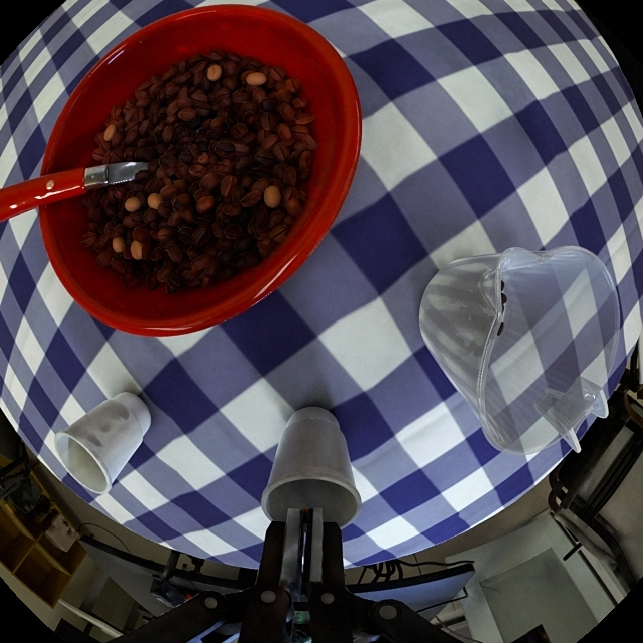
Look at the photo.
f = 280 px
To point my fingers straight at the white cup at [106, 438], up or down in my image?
It's up.

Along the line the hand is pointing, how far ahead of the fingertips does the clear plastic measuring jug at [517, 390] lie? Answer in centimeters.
It's 3.2 centimetres.

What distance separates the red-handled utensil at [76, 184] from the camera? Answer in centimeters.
It's about 8.9 centimetres away.

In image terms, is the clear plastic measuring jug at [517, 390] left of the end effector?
No.

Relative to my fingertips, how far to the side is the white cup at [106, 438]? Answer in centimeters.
About 11.4 centimetres to the left.

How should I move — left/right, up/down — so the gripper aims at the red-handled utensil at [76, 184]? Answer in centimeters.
Adjust 11.2 centimetres to the left and 15.1 centimetres up.

